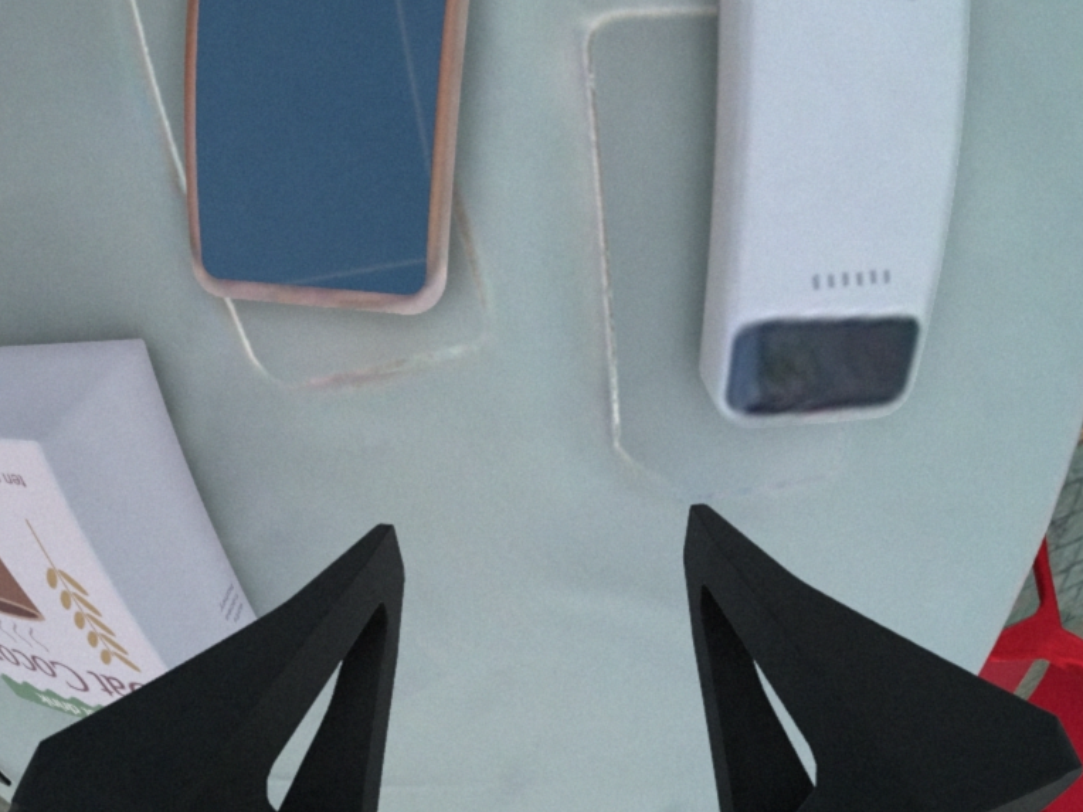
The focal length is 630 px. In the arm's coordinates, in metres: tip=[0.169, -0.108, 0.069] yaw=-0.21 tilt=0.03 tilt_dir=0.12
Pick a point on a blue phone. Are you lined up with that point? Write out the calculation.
Blue phone: pixel (343, 210)
Spot straight below the gripper: (534, 326)
Offset right in the image ~ -0.052 m
Offset up in the image ~ 0.043 m
Image right, in the arm's axes = (cos(yaw), sin(yaw)) = (cos(-0.21), sin(-0.21)) = (0.978, -0.208)
Image up, in the arm's axes = (-sin(yaw), cos(yaw)) = (0.208, 0.978)
Move = offset right * image right + offset up * image up = -0.052 * (0.978, -0.208) + 0.043 * (0.208, 0.978) = (-0.042, 0.053) m
Goal = tip + move = (0.169, -0.108) + (-0.042, 0.053) = (0.127, -0.055) m
Distance to move = sqrt((-0.042)**2 + 0.053**2) = 0.068 m
Lined up (within 0.02 m)? 0.068 >= 0.02, so no
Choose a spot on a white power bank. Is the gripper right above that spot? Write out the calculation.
White power bank: pixel (848, 196)
Spot straight below the gripper: (534, 326)
Offset right in the image ~ 0.084 m
Offset up in the image ~ 0.048 m
Image right, in the arm's axes = (cos(yaw), sin(yaw)) = (cos(-0.21), sin(-0.21)) = (0.978, -0.208)
Image up, in the arm's axes = (-sin(yaw), cos(yaw)) = (0.208, 0.978)
Move = offset right * image right + offset up * image up = 0.084 * (0.978, -0.208) + 0.048 * (0.208, 0.978) = (0.092, 0.029) m
Goal = tip + move = (0.169, -0.108) + (0.092, 0.029) = (0.261, -0.079) m
Distance to move = sqrt(0.092**2 + 0.029**2) = 0.096 m
Lined up (within 0.02 m)? 0.096 >= 0.02, so no
